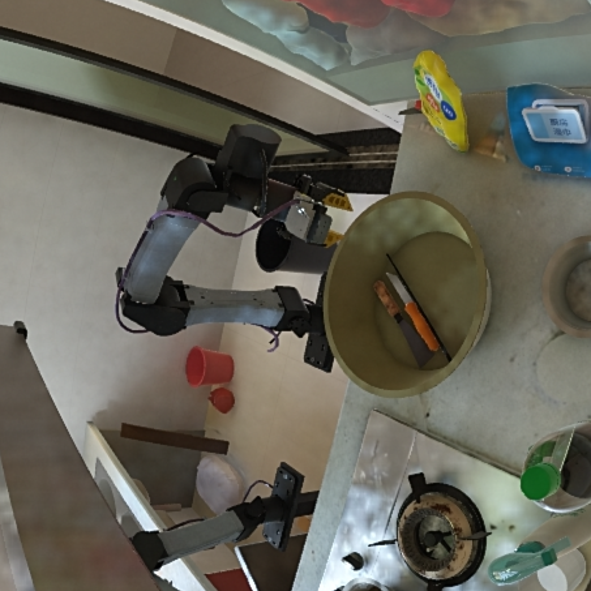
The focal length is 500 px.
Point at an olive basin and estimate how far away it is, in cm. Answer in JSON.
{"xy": [450, 278], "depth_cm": 83.6}
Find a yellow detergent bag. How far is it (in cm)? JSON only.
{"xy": [427, 68], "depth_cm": 74.0}
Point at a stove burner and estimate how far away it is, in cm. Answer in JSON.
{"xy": [409, 553], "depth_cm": 77.6}
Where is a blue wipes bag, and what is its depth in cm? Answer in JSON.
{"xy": [543, 146], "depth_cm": 68.7}
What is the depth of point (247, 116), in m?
1.86
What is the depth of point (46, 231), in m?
2.16
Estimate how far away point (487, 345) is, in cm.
76.8
